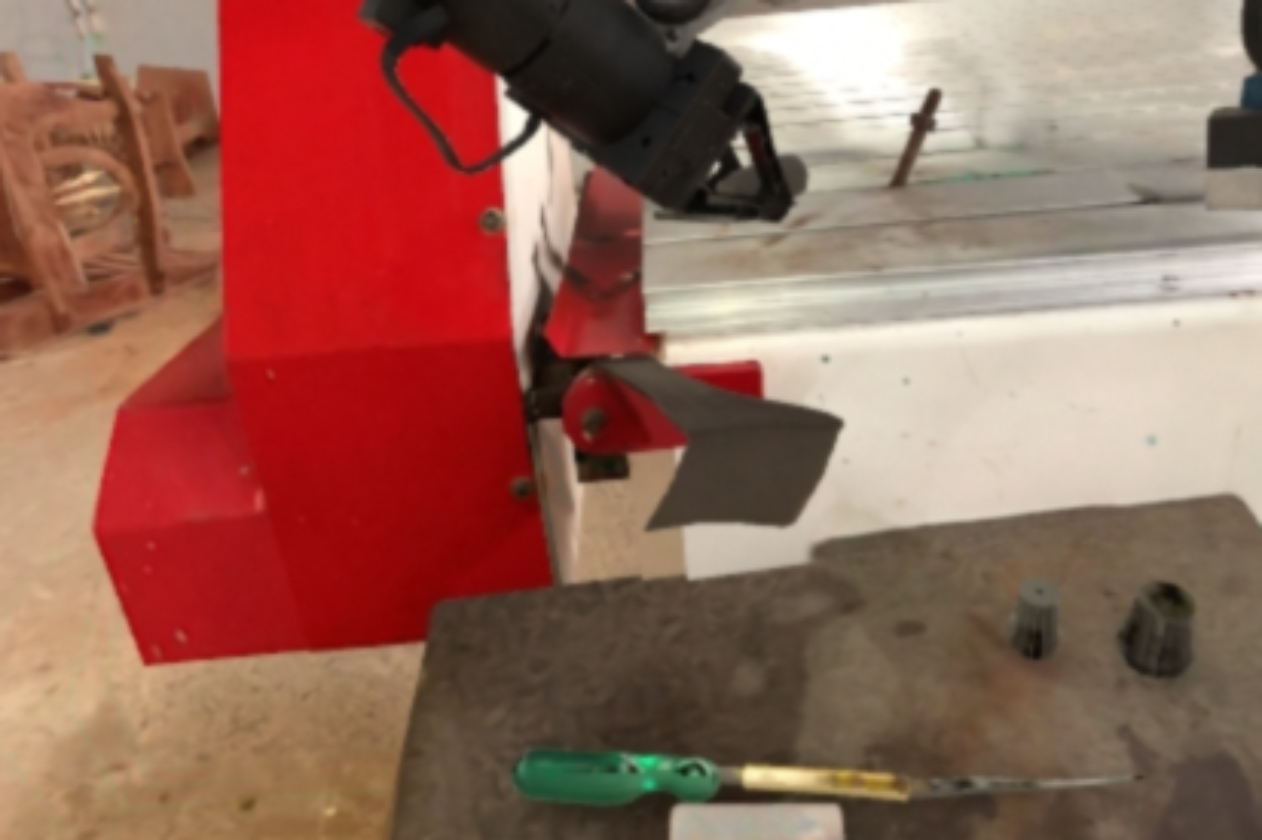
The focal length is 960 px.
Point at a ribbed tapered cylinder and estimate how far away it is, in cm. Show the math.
Pixel: (1165, 630)
Endpoints: (1155, 581), (1155, 678)
Size in the image = 678 - 581 = 97 px
True size ~ 6.0 cm
Distance from the camera = focal length * true size / size in the image = 960 * 6.0 / 97 = 59.4 cm
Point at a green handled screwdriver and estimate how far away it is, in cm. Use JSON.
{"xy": [575, 768], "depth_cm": 56.6}
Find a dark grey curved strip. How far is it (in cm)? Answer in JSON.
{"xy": [783, 453], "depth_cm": 53.8}
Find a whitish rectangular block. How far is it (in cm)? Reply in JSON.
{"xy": [719, 829], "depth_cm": 53.0}
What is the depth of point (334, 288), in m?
0.663
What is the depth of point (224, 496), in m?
0.714
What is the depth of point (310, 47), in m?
0.690
